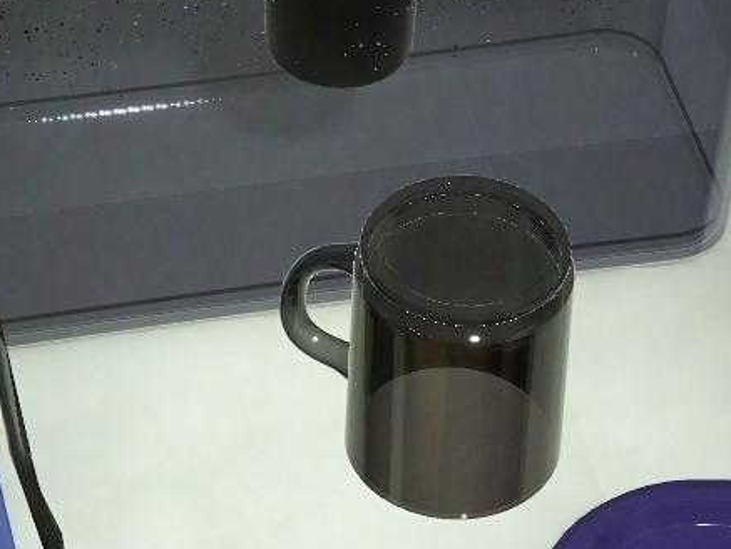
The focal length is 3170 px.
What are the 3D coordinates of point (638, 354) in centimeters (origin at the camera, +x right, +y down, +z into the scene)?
(9.3, 2.7, 108.2)

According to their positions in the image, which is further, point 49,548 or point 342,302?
point 342,302

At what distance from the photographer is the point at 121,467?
1037 mm

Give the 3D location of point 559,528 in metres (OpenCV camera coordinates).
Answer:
(0.063, 0.082, 1.024)

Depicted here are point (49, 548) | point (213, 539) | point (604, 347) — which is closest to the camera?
point (49, 548)

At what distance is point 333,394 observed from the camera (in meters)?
1.064

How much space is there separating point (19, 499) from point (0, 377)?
247mm

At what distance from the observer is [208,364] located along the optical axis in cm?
107.3

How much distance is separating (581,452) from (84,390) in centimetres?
16.8

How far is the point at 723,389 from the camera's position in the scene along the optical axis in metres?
1.071

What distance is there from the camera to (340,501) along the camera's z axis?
3.377ft

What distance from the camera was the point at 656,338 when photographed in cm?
108.8

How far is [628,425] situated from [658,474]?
0.077 ft

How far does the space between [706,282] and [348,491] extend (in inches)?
6.36

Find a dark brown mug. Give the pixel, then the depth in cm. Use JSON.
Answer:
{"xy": [459, 320], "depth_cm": 96.5}

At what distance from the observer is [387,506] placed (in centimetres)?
102.8

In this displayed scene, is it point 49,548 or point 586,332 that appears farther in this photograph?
point 586,332

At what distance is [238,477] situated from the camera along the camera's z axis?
1.036m
